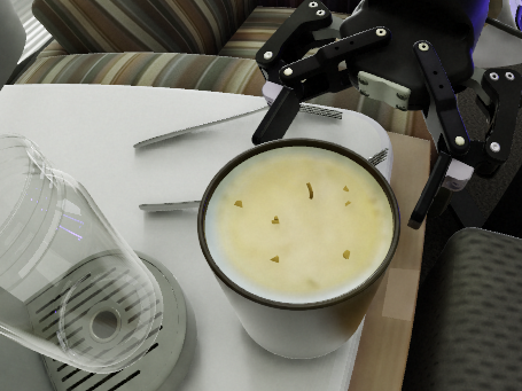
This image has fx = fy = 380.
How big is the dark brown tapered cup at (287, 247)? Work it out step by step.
True span ≈ 10.2 cm
Edges: (246, 329), (339, 144)
Span in the image = √((339 − 246)² + (329 − 144)²) = 207 px
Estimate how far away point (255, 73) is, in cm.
46.3
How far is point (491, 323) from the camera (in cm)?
28.9
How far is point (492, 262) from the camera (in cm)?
32.3
